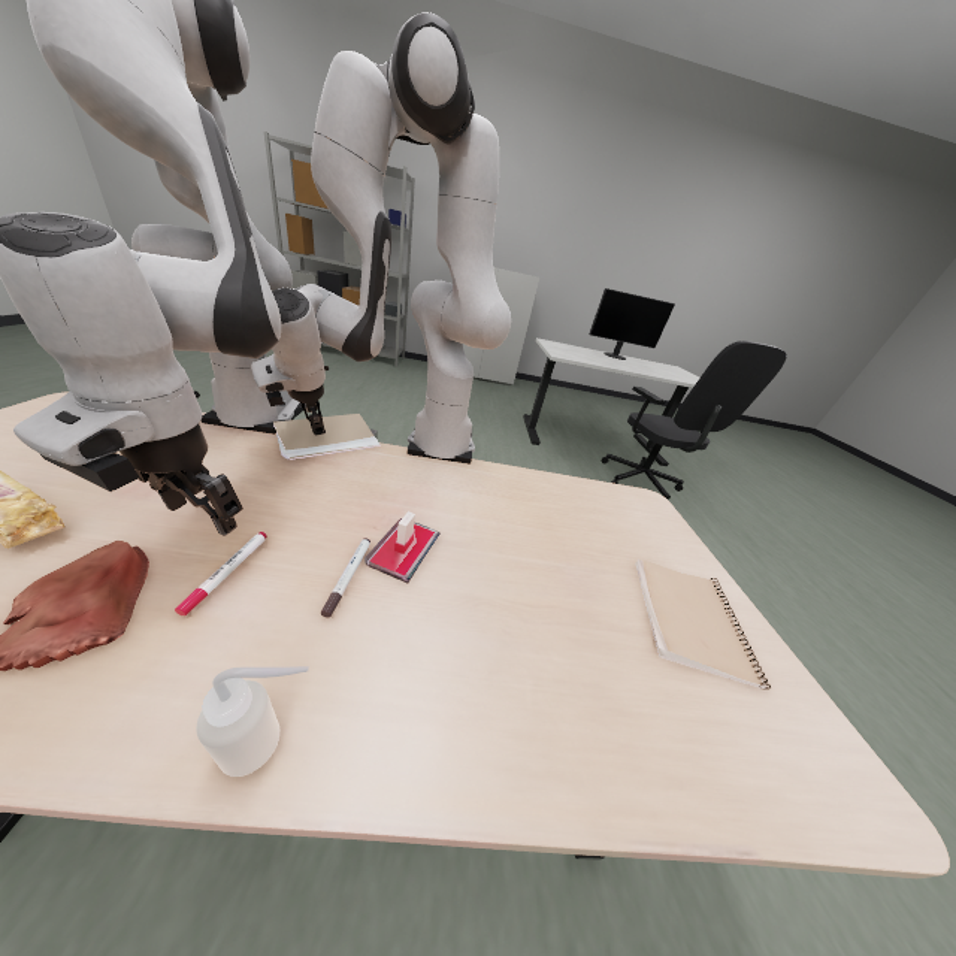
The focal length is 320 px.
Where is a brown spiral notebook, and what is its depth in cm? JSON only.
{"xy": [669, 602], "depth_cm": 57.4}
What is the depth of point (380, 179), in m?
0.54
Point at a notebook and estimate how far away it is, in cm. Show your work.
Location: (359, 438)
Edges: (278, 441), (368, 428)
Apparent size = √((368 - 278)² + (441 - 428)²) = 91 px
Real size ≈ 21.9 cm
Depth = focal length × real size / apparent size = 320 × 21.9 / 91 = 77.0 cm
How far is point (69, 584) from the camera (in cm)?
40.4
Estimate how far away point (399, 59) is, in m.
0.42
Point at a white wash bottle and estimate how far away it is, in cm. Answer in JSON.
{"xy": [241, 756], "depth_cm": 28.3}
